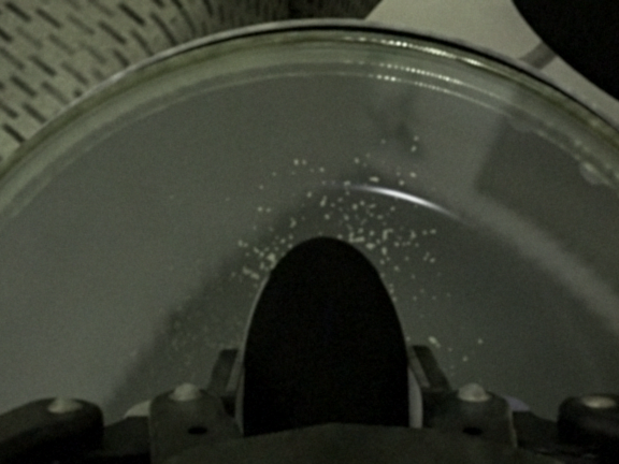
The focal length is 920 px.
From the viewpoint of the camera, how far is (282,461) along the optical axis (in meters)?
0.058

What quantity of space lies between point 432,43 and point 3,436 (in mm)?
182

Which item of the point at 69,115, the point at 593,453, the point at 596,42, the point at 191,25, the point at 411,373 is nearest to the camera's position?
the point at 593,453

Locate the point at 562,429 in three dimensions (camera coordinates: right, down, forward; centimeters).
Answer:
(3.9, 3.1, 14.3)

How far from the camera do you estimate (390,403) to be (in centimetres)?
17.5

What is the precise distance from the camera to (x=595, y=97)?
381 millimetres

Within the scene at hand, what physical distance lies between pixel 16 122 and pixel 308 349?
291mm

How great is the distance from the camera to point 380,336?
7.08 inches

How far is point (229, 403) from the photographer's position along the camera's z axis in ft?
0.516

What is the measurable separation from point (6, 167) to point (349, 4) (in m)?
0.479

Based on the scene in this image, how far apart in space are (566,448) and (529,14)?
0.584 feet

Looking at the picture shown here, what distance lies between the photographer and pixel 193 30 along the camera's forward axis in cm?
46.6

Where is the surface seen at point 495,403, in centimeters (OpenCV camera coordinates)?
(3.0, 2.7, 14.6)

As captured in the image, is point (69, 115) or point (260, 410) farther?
point (69, 115)

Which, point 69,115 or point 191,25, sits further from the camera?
point 191,25

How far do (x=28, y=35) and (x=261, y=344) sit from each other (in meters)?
0.312

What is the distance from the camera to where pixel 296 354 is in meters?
0.178

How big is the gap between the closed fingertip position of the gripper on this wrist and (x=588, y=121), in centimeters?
11.5

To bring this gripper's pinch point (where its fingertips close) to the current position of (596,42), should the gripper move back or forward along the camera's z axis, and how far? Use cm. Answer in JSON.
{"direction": "forward", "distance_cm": 8.0}

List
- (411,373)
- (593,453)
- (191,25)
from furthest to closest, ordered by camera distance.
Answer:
(191,25) → (411,373) → (593,453)

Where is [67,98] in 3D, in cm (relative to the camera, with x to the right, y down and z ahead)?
(-11.4, -6.3, 43.1)

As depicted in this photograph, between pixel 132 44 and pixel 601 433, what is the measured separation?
1.163ft

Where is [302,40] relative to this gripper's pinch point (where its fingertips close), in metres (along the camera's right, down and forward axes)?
(-0.005, -0.090, 0.069)

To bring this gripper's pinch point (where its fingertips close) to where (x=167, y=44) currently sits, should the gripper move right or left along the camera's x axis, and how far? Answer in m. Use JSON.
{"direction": "left", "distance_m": 0.074}

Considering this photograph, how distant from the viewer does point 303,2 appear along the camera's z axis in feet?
1.908

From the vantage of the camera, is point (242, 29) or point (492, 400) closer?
point (492, 400)

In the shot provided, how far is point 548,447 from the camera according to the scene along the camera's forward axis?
5.55 inches
